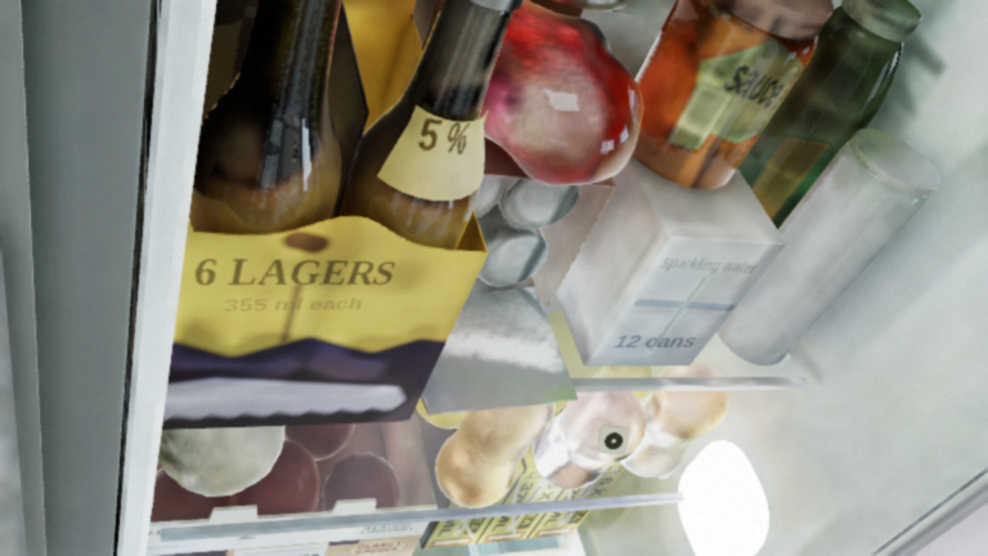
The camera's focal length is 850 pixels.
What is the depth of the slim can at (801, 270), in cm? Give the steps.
Real size ≈ 16.8 cm
Endpoints: (731, 352), (909, 145)
Apparent size = √((909 - 731)² + (352 - 145)²) = 273 px
Depth = focal length · real size / apparent size = 850 · 16.8 / 273 = 52.3 cm
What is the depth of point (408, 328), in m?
0.387
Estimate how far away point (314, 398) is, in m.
0.410
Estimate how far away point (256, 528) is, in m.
0.557
